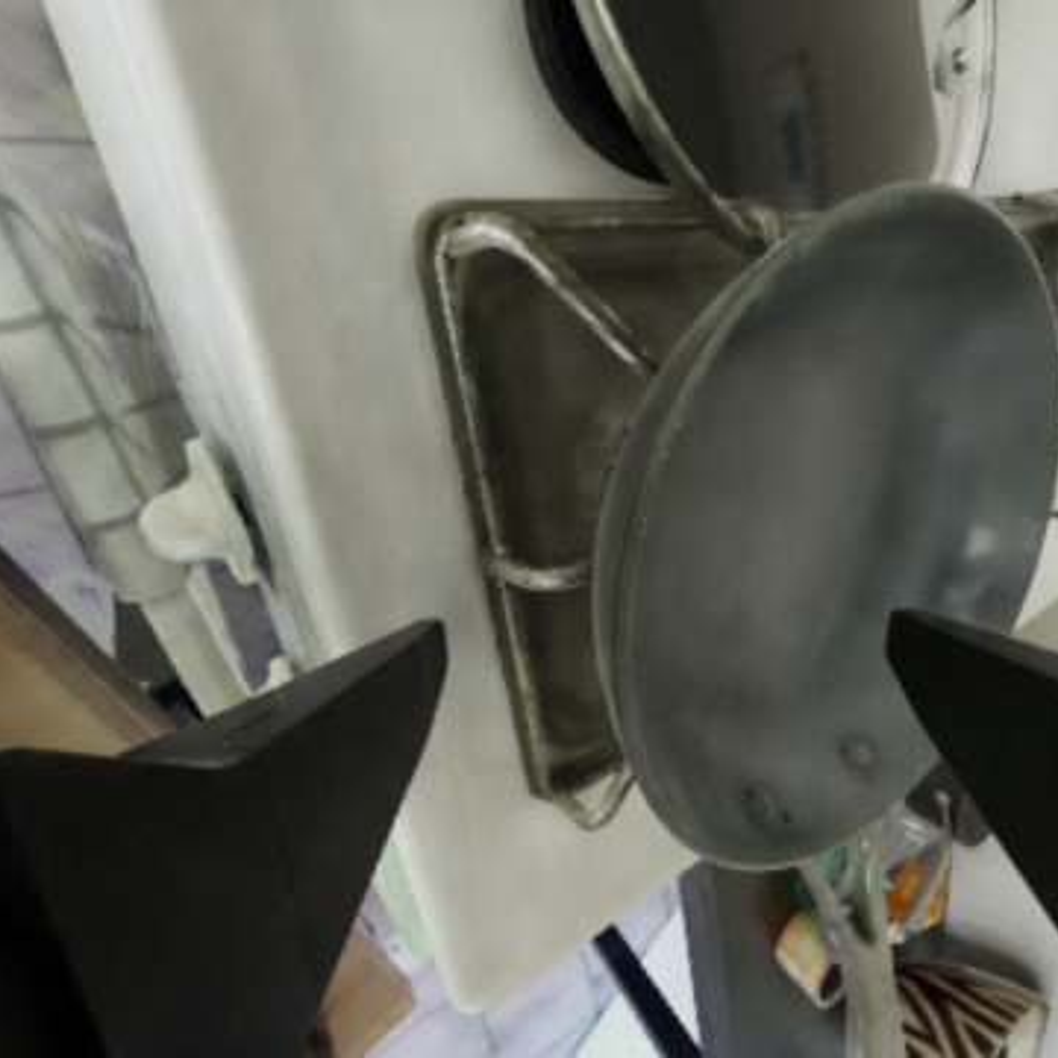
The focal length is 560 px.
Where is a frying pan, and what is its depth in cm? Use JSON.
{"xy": [833, 424], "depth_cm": 21.1}
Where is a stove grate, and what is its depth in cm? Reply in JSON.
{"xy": [1056, 195], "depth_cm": 29.1}
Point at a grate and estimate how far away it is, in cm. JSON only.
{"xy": [509, 233], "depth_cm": 14.0}
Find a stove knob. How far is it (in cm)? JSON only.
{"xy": [180, 533], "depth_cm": 18.1}
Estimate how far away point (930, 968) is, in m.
0.873
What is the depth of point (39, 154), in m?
0.724
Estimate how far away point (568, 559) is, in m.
0.235
